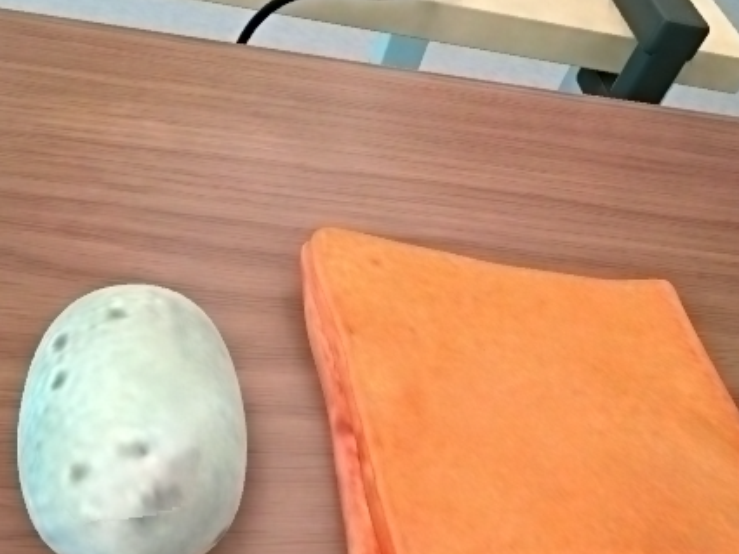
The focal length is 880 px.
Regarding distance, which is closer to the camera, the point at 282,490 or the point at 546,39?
the point at 282,490

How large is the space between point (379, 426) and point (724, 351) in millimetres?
121

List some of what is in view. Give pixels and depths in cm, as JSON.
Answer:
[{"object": "potato like stone", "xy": [103, 476], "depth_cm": 14.0}, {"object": "orange cloth", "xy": [630, 495], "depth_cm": 19.7}]

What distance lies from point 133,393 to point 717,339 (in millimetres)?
181

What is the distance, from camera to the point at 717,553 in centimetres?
19.3

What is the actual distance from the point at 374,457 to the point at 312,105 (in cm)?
14.1

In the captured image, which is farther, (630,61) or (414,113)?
(630,61)

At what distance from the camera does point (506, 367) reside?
0.213 meters

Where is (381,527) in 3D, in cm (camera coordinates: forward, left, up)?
(17.5, -0.2, -5.0)

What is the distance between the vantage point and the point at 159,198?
23.6cm

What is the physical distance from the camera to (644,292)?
0.249m

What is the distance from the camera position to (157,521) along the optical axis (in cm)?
14.0

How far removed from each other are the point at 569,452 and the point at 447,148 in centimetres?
12.4

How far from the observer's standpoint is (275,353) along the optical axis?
0.689 ft

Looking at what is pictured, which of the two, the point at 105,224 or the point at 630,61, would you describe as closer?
the point at 105,224

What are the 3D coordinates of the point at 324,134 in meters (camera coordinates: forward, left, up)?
(0.278, 0.014, 0.045)

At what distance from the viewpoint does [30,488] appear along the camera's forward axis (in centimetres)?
14.3

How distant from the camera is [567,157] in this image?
309 millimetres
